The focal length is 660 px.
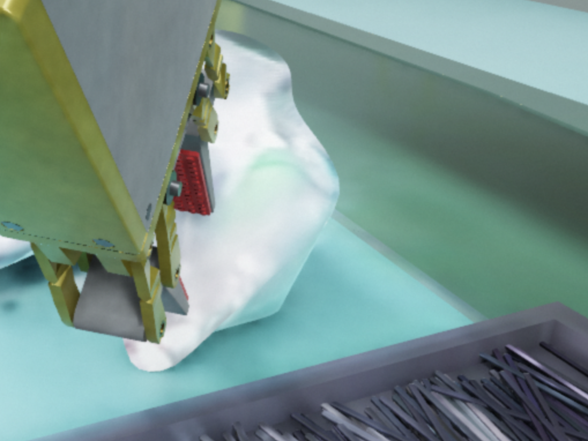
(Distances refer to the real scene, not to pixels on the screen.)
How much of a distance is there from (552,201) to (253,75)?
11.72 inches

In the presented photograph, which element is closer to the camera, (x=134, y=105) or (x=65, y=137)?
(x=65, y=137)

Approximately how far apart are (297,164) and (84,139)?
0.23 metres

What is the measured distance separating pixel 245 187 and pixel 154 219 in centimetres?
16.3

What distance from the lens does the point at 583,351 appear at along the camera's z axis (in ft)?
1.15

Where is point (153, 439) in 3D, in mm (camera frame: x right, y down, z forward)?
(-56, 87, 262)

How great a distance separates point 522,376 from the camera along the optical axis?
1.067ft

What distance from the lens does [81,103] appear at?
10.8 centimetres

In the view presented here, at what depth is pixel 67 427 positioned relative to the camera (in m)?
0.28

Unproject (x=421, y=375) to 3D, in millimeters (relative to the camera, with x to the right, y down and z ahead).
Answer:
(62, 76, 323)

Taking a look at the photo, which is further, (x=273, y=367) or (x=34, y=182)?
(x=273, y=367)

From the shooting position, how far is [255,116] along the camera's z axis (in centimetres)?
38.6

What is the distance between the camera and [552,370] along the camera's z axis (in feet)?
1.11

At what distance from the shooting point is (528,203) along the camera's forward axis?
0.56 m

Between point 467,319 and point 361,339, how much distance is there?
0.07 m

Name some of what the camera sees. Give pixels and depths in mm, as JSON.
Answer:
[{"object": "dark grey strip", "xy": [434, 440], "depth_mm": 280}]

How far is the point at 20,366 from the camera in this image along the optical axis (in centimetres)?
31.2

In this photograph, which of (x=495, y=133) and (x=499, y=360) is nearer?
(x=499, y=360)
